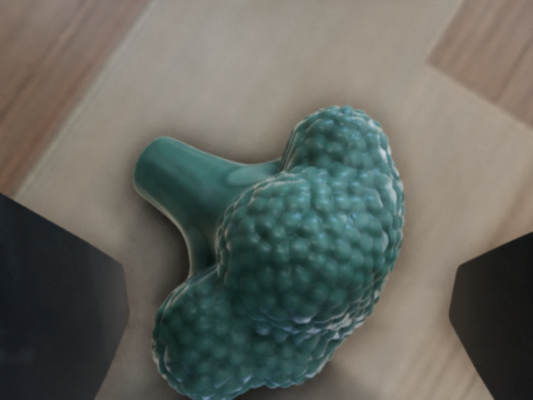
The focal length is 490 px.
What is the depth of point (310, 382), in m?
0.102
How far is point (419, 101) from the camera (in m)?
0.108
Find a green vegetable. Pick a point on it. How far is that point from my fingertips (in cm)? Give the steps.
Where the fingertips would meet: pixel (289, 288), depth ≈ 8.9 cm
Green vegetable: pixel (263, 311), depth ≈ 7.1 cm
Forward = object depth - fingertip depth = 7.1 - 8.9 = -1.8 cm
Right of the fingertips ≈ -0.5 cm
Down from the fingertips ≈ 0.0 cm
Distance = √(forward² + right² + down²) = √((-1.8)² + (-0.5)² + 0.0²) = 1.9 cm
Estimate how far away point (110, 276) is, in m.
0.080
